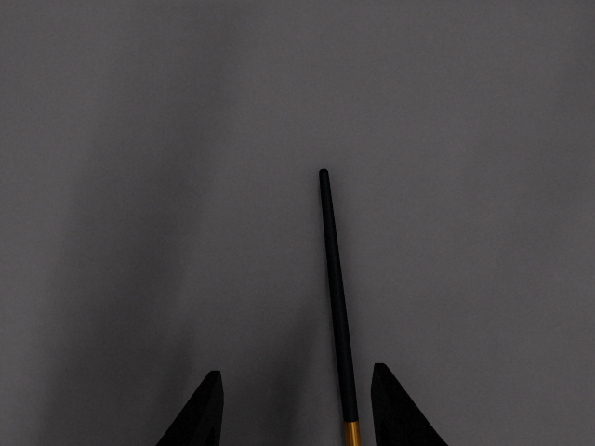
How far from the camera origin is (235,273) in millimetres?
175

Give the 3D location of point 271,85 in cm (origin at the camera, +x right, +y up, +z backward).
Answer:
(-1.1, 5.9, -17.1)

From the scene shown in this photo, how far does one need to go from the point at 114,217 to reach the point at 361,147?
11.2 centimetres

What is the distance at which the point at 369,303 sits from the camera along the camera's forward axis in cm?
17.5

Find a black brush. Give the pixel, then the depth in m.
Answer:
[335, 265], 0.169 m

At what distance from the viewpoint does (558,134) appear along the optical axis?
6.69 inches

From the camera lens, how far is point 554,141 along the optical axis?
0.170m

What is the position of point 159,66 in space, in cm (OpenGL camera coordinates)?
(-5.9, 6.7, -17.1)

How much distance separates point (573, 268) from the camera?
17.3 cm

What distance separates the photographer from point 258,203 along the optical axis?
0.570 ft

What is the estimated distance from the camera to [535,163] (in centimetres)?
17.1

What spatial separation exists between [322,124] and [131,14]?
0.308ft

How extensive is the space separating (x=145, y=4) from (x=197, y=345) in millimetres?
149

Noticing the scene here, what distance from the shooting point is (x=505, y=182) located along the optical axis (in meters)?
0.171

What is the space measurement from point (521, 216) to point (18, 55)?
8.96 inches
